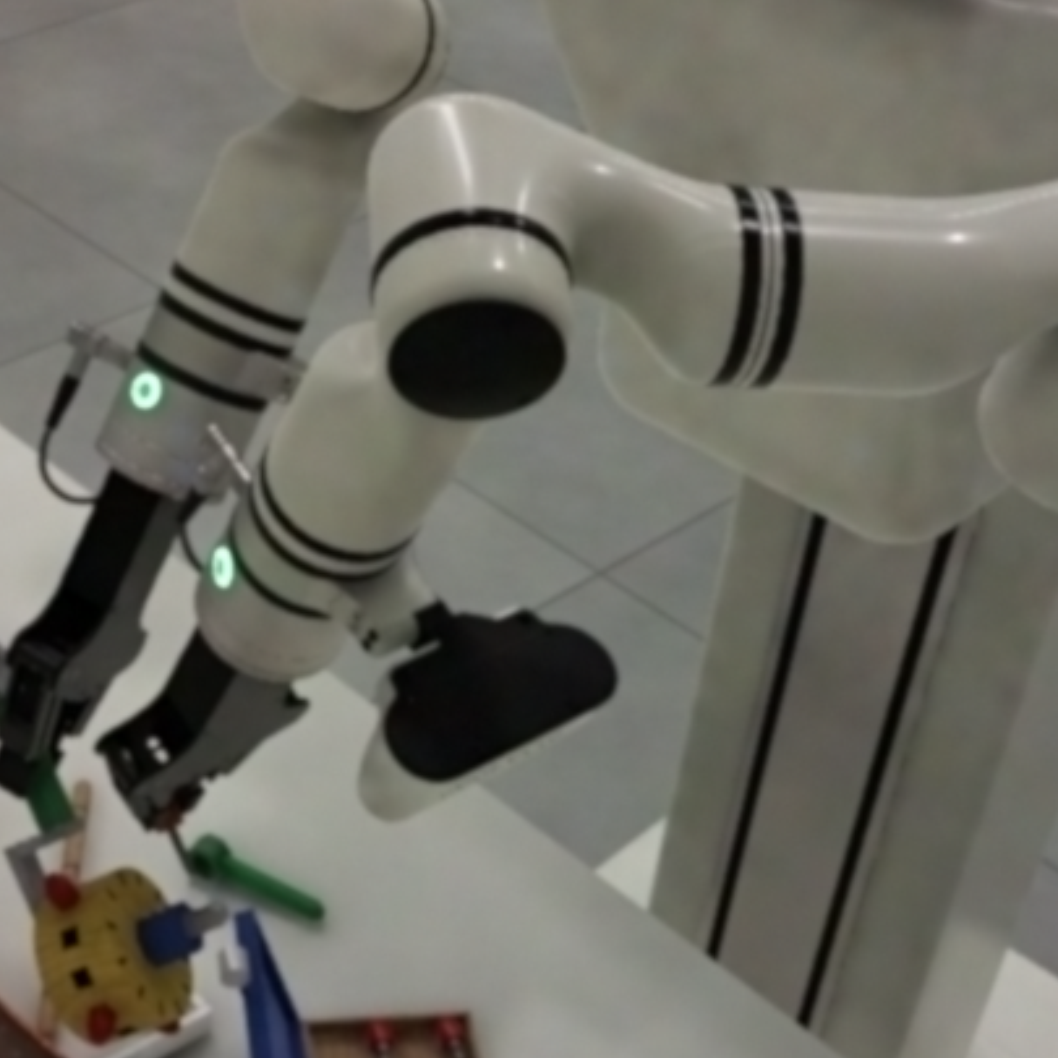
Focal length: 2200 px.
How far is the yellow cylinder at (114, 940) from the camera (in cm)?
90.8
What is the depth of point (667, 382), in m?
1.055
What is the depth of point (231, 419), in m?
0.862
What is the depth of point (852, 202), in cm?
63.6
